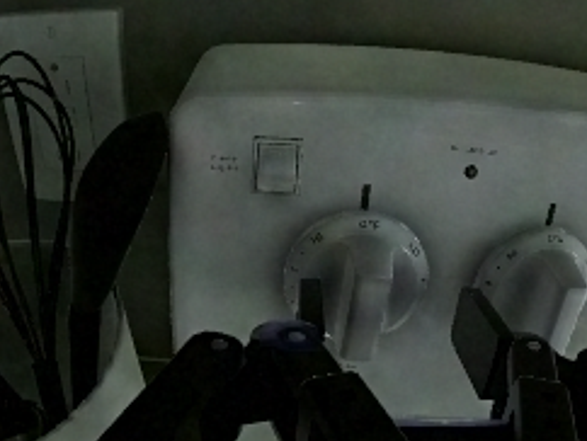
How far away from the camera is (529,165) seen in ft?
0.55

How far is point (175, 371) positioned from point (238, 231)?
0.08m

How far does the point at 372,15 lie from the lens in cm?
22.8

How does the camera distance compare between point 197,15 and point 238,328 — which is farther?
point 197,15

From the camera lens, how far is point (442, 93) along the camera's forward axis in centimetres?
16.7

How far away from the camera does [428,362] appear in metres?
0.20

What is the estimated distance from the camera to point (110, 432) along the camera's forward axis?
0.272 ft

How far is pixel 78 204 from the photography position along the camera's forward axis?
17.6 cm

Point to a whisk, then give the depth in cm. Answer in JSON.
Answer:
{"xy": [42, 376], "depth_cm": 22.1}

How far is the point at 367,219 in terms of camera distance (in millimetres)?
169

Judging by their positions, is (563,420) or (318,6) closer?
(563,420)

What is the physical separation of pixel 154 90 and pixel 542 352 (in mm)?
217

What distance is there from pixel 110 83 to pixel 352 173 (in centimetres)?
14.1

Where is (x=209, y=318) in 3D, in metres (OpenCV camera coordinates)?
(-0.033, 0.038, 0.193)

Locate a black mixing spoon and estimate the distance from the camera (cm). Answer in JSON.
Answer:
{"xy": [98, 265], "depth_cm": 17.5}

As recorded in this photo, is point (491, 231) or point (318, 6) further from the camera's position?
point (318, 6)

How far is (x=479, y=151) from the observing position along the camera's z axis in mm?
167

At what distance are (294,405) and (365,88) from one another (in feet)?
0.34

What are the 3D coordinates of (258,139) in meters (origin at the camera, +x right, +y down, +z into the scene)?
(-0.011, -0.027, 0.164)

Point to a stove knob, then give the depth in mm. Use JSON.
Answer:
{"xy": [384, 258], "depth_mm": 158}

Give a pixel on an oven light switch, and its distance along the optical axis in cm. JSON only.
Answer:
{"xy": [280, 163], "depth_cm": 16.6}
